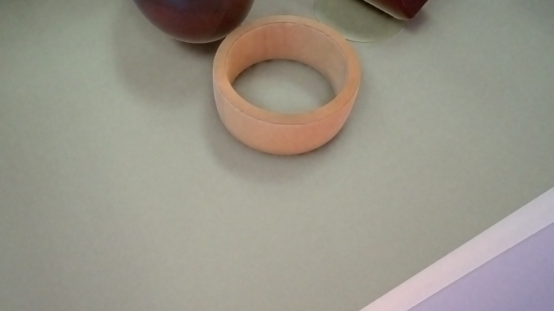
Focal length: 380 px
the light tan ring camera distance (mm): 99
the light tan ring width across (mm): 39
